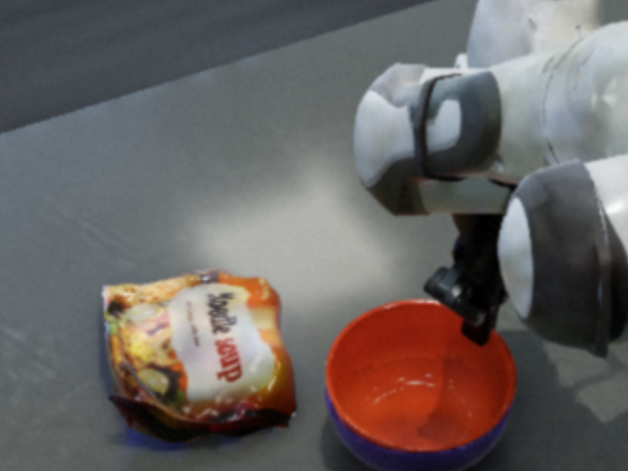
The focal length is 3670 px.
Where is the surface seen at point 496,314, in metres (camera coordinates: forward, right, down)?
(2.670, 0.133, 0.058)

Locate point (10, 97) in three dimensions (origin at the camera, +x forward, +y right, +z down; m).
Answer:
(4.541, -0.375, -0.171)

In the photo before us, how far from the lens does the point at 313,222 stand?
2887 millimetres

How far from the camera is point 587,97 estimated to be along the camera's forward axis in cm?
209.1

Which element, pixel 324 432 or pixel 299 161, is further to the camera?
pixel 299 161

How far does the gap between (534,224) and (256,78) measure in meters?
1.05

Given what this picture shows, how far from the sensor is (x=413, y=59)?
3.05 metres

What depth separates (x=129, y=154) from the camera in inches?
116.52

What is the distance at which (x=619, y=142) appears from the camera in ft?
6.81

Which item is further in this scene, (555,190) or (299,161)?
(299,161)

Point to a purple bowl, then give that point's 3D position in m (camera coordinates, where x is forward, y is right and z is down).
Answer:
[375,454], at (2.624, 0.044, 0.157)

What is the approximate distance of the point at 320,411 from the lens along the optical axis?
271.4 centimetres

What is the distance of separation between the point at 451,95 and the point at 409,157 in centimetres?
8.5

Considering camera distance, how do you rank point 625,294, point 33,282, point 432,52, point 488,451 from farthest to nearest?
point 432,52 → point 33,282 → point 488,451 → point 625,294

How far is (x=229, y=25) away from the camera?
4647mm

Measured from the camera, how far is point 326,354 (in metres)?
2.76

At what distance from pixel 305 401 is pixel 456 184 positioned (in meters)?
0.38

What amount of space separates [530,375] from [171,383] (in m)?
0.27
